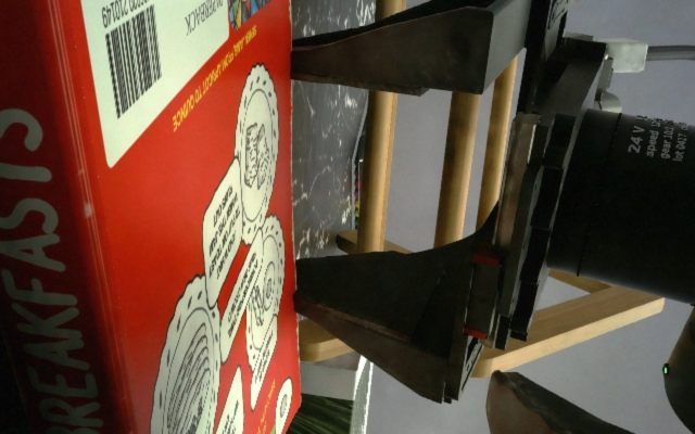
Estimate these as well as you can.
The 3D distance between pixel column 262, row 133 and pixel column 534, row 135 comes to 0.075 m.
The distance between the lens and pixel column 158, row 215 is 0.101 m.
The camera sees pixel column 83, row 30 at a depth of 0.072 m.
